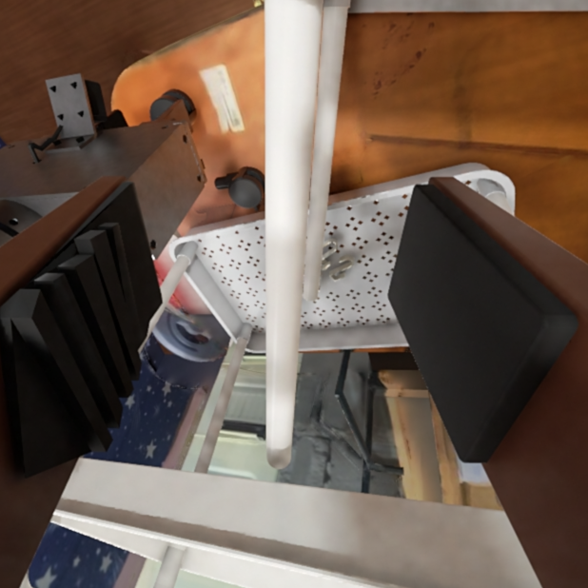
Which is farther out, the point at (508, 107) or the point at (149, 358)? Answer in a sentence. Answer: Between the point at (508, 107) and the point at (149, 358), the object deeper in the scene is the point at (149, 358).
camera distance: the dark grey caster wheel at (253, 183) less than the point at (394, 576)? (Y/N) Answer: N.
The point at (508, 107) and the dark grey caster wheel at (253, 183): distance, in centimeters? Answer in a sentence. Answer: The actual distance between the point at (508, 107) and the dark grey caster wheel at (253, 183) is close to 22.3cm.
